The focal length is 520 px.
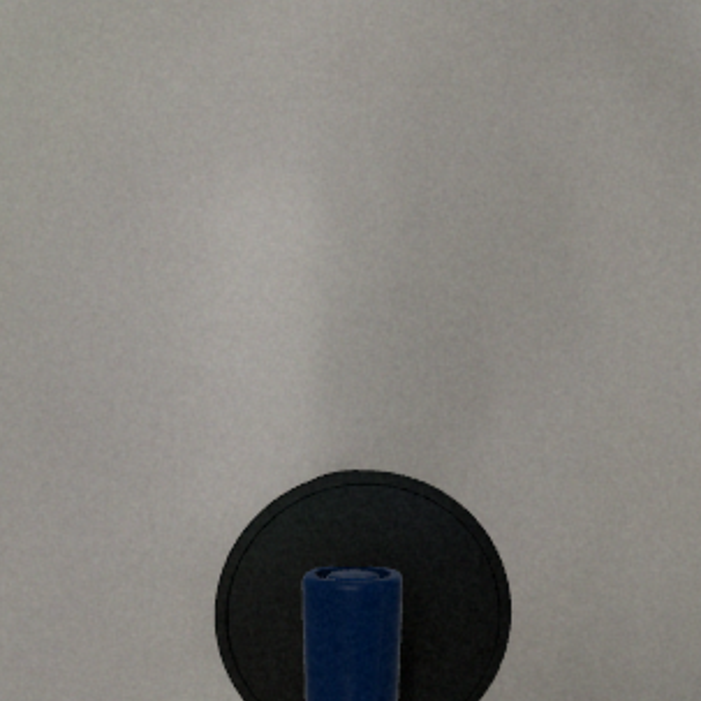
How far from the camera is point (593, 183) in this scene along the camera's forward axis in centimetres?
28.1

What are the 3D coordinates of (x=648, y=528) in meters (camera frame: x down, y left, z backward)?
(0.083, -0.157, -0.230)

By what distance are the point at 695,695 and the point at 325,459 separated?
25.4 cm

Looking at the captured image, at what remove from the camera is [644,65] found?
0.317 m

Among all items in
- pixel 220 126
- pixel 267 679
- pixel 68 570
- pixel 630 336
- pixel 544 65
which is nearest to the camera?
pixel 267 679

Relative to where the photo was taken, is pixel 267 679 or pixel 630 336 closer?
pixel 267 679

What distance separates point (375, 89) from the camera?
0.962 feet

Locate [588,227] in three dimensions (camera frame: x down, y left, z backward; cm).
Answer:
(-7.6, -13.2, -27.3)

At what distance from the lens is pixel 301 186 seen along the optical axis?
0.273 meters

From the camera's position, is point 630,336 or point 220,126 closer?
point 630,336

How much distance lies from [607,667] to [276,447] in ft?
0.672

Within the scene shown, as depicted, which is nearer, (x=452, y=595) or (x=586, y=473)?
(x=452, y=595)

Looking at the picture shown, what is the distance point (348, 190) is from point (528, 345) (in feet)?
0.399

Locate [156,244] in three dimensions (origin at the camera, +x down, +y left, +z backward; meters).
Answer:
(-0.061, 0.100, -0.263)

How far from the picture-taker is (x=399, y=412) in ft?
0.793

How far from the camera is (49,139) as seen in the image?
11.24 inches

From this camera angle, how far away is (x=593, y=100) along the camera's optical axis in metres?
0.301

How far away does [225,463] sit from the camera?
234mm

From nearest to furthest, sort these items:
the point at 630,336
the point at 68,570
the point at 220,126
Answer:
the point at 68,570 < the point at 630,336 < the point at 220,126

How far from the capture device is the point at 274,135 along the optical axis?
11.11 inches

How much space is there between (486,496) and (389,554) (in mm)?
116

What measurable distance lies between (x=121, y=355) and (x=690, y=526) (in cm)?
31.3

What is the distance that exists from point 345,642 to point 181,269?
22.6 centimetres
